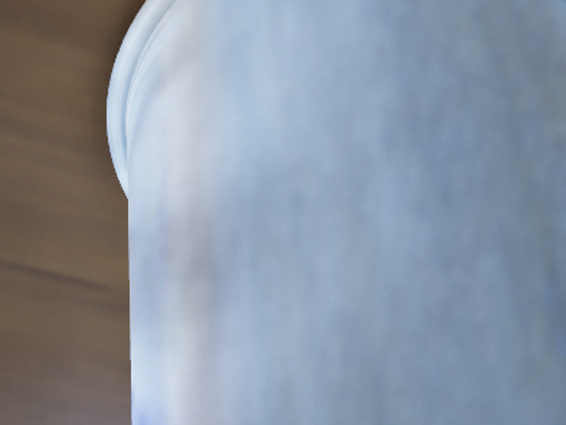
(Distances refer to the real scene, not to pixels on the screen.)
Quick check: how far is the spot at (128, 418) from the spot at (72, 55)? No need to be exact. Write numbers in words.
Seven centimetres.
how far away is the spot at (480, 334) from the camera in this shot
No need to be exact. Write numbers in words.
Eight centimetres.
Report the depth value at the spot at (128, 418). No need to be exact. Write numbers in words.
Eighteen centimetres.
Given the spot at (0, 336) and the spot at (209, 95), return the one closer to the camera.
The spot at (209, 95).
The spot at (101, 358) — depth? No need to be exact. Write numbers in words.
Seventeen centimetres.
For this image, is the camera closer to the spot at (251, 82) or not, when compared with the spot at (72, 55)?
Yes.
